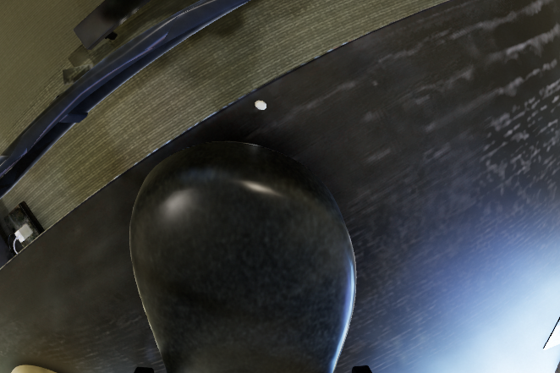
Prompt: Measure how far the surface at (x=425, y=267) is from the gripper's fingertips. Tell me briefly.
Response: The gap is 98 mm.

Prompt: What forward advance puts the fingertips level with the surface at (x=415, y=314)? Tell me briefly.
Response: Still 18 mm.

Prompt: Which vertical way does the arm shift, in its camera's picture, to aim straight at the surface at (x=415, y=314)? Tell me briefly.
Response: Up, as the camera sees it.

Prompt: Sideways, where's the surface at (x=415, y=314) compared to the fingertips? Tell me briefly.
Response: For the surface at (x=415, y=314): 90 mm right.

